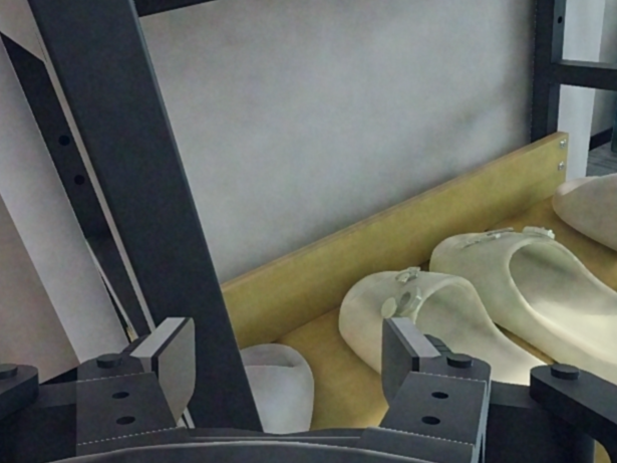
**Figure out the depth difference between the spot at (11, 228) and the closer spot at (376, 446)
(Unit: inches)**
About 38.4 in

**Figure out the depth difference between the spot at (614, 348) and the closer spot at (118, 111)
(Unit: inches)**
About 11.3 in

**Figure out the depth difference between the spot at (2, 250) and the closer spot at (321, 286)
(Unit: inches)**
About 19.2 in

**At what distance from the camera does the spot at (506, 321) appear? (Unit: inches)**
About 19.4 in

